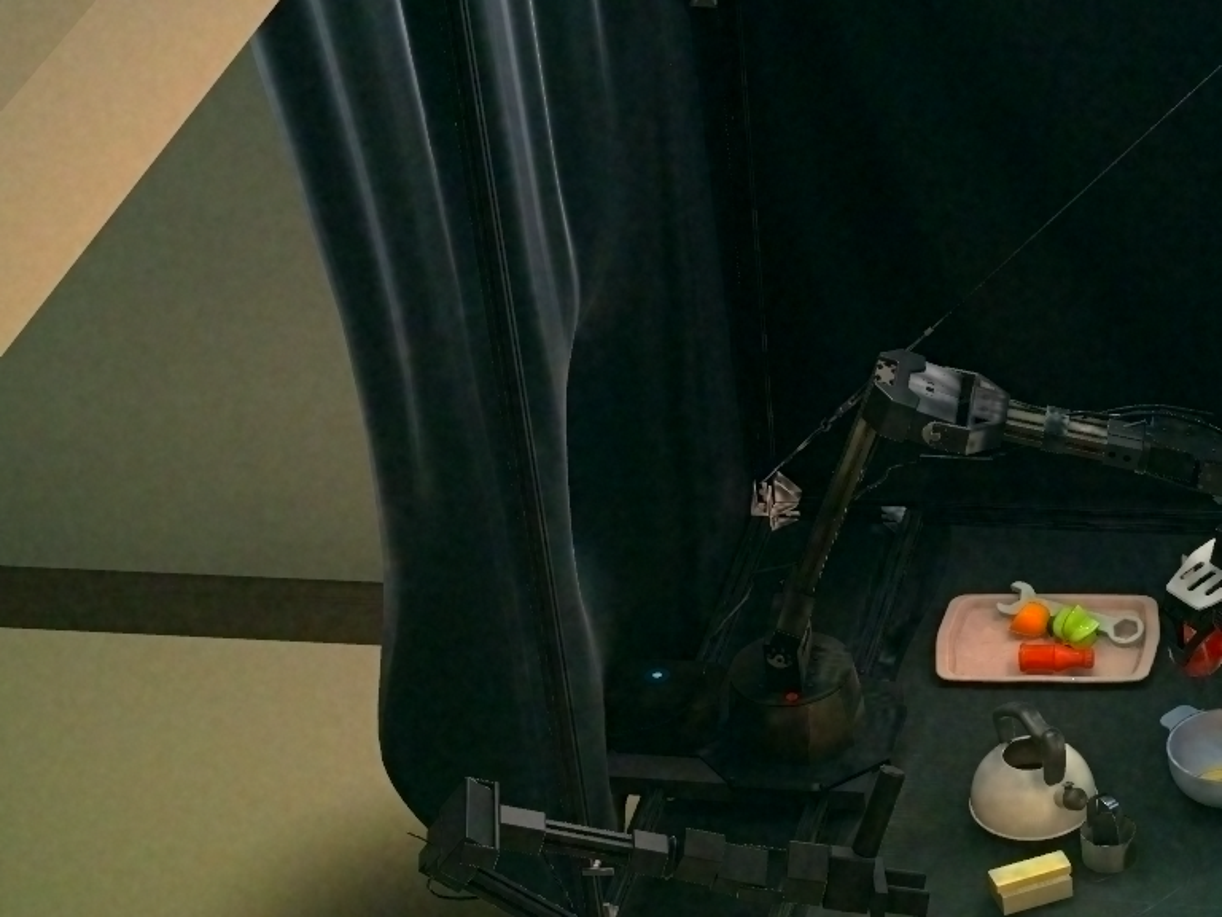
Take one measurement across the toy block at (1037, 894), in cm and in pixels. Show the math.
Physical size ≈ 7.4 cm
Opposite edges: (994, 899), (1072, 890)
Size in the image = √((1072 - 994)² + (899 - 890)²) = 79 px
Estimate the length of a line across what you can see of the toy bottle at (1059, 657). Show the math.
Physical size ≈ 7.7 cm
Opposite edges: (1018, 657), (1094, 657)
Size in the image = 1094 - 1018 = 76 px
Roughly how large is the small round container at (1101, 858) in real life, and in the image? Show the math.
Physical size ≈ 7.8 cm
Opposite edges: (1105, 792), (1110, 872)
Size in the image = √((1110 - 1105)² + (872 - 792)²) = 80 px
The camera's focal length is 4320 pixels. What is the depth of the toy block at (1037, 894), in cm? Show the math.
Distance from the camera = focal length × physical size / size in the image = 4320 × 7.4 / 79 = 404.7 cm
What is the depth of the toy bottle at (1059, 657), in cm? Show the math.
Distance from the camera = focal length × physical size / size in the image = 4320 × 7.7 / 76 = 437.7 cm
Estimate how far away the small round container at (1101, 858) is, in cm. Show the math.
Distance from the camera = focal length × physical size / size in the image = 4320 × 7.8 / 80 = 421.2 cm
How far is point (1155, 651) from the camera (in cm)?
439.3
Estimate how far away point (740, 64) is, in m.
4.388
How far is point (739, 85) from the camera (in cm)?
440.1
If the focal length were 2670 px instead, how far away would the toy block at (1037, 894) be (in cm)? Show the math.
Distance from the camera = focal length × physical size / size in the image = 2670 × 7.4 / 79 = 250.1 cm
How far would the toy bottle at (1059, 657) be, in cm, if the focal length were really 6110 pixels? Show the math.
Distance from the camera = focal length × physical size / size in the image = 6110 × 7.7 / 76 = 619.0 cm
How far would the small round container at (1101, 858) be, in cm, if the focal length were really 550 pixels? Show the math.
Distance from the camera = focal length × physical size / size in the image = 550 × 7.8 / 80 = 53.6 cm
